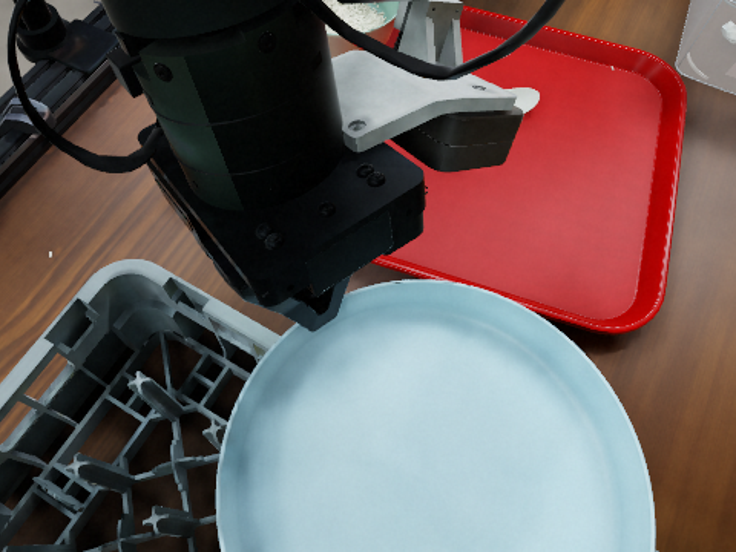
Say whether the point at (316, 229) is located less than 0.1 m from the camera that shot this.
Nope.

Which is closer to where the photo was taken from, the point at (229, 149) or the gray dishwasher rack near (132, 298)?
the point at (229, 149)

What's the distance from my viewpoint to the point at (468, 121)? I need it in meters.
0.208 m.

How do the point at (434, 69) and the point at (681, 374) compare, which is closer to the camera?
The nearer one is the point at (434, 69).

